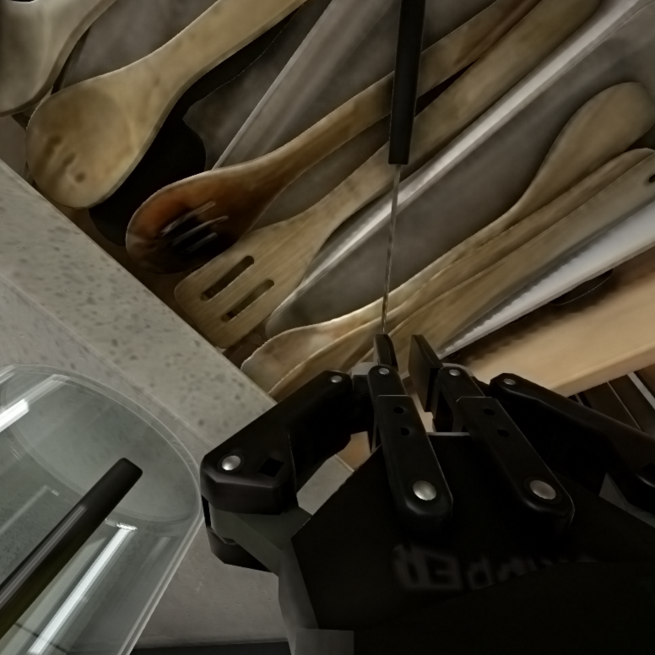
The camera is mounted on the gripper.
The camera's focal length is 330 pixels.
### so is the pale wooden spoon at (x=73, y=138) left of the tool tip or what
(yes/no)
yes

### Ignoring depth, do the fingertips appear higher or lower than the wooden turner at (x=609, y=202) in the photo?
lower

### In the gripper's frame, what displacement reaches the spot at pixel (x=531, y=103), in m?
right: 0.08 metres, up: 0.13 metres, forward: 0.05 metres

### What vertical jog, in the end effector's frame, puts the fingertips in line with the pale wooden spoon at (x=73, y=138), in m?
up: 0.11 metres

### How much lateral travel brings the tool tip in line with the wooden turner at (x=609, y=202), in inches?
right: 5 inches

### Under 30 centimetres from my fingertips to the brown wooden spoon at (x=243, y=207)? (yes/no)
yes

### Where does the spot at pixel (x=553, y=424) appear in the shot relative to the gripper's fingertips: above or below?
below

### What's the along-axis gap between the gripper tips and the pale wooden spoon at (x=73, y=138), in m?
0.07 metres

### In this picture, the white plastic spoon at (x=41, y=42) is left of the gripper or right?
left

